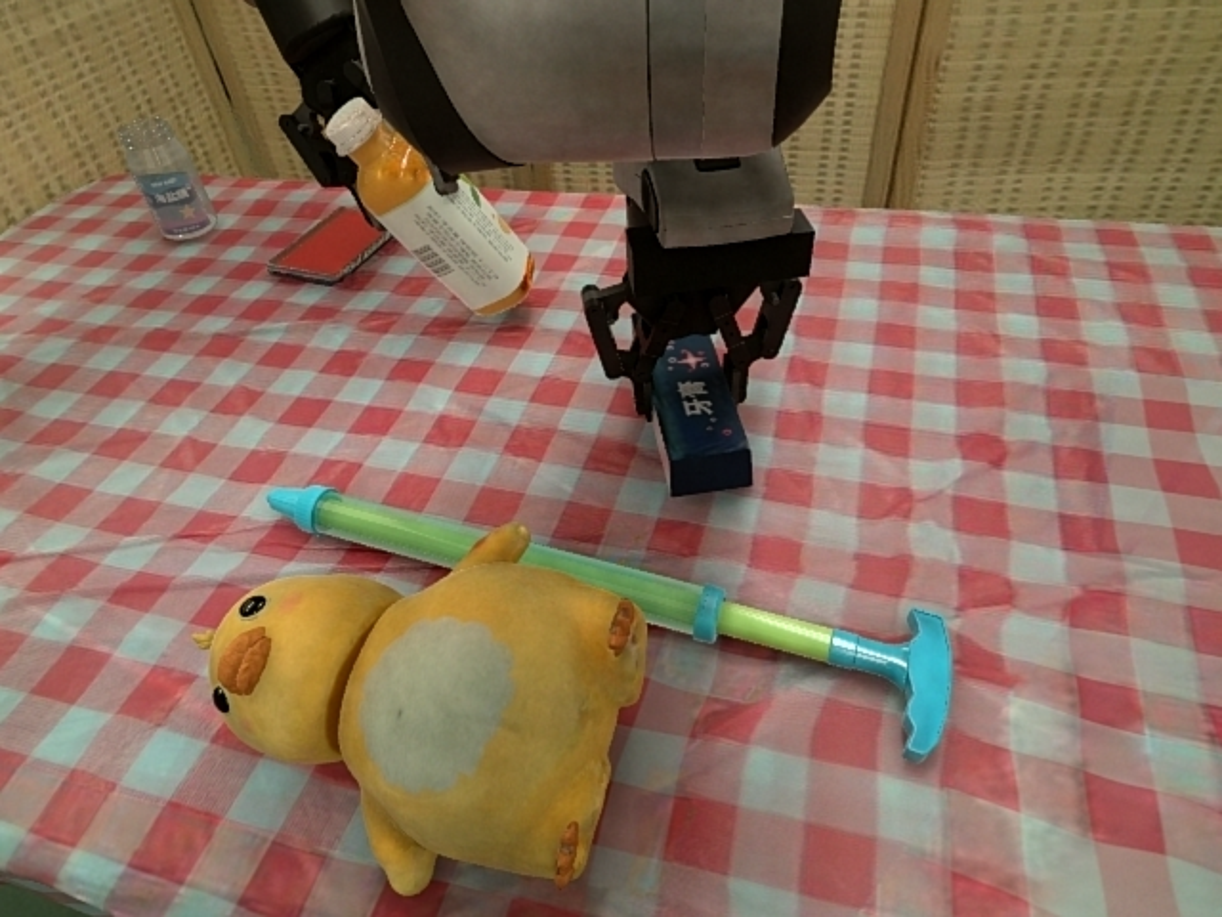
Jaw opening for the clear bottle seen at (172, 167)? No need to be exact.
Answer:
2 in.
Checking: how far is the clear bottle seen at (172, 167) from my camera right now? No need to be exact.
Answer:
30 in.
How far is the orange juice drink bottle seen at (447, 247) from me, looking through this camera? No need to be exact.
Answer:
23 in.
